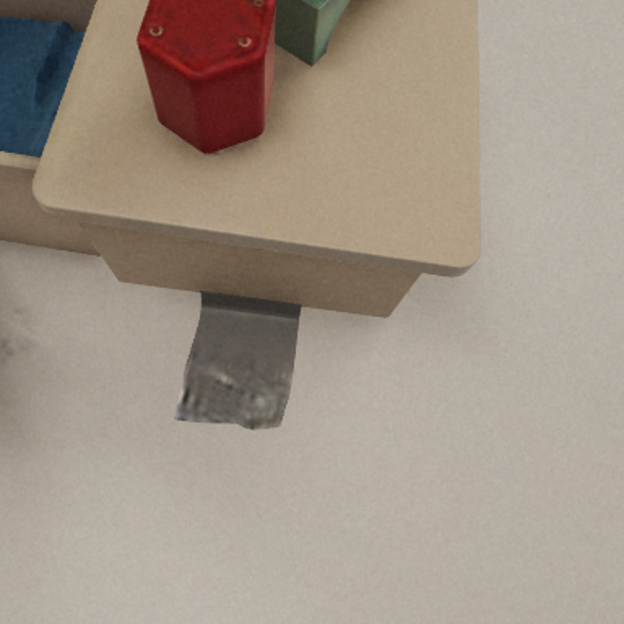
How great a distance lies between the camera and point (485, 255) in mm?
312

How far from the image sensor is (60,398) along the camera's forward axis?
274 mm

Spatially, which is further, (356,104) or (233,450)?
(233,450)

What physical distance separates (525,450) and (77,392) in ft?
0.66

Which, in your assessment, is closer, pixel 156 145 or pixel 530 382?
pixel 156 145

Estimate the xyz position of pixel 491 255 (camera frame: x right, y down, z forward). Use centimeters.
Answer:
(8.8, -2.9, 31.2)

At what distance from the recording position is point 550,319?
305 mm

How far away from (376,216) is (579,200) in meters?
0.17

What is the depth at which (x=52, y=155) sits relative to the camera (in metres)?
0.20

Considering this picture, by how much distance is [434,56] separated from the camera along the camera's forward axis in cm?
21.8

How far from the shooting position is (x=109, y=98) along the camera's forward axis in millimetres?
203

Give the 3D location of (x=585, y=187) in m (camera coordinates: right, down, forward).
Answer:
(0.141, -0.066, 0.327)

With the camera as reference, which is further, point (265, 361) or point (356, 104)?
point (265, 361)

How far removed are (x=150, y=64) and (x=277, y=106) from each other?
0.05 m

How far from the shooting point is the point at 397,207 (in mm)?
199

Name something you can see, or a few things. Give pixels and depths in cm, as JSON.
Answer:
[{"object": "red hexagonal block", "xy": [190, 83], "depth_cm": 16.1}]

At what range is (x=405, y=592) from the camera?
26.7cm

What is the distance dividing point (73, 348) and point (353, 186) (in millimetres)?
162
